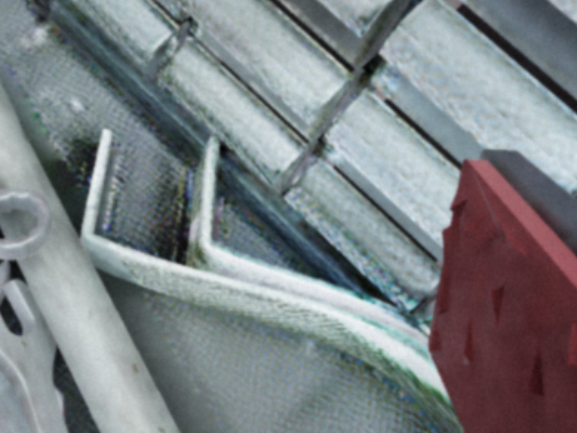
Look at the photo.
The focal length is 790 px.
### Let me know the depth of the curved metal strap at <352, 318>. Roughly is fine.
0.24 m

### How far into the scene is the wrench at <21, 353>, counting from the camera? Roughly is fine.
0.22 m

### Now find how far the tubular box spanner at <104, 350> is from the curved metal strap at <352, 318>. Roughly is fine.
0.08 m

